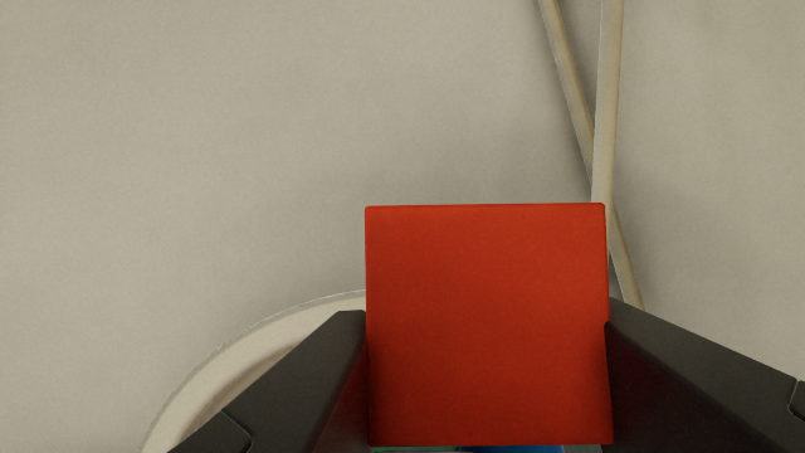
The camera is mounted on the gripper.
fingertip plane to the wooden stick seen at column 557, row 37 = 129 millimetres
sideways offset of the wooden stick seen at column 557, row 37 from fingertips = 39 millimetres right
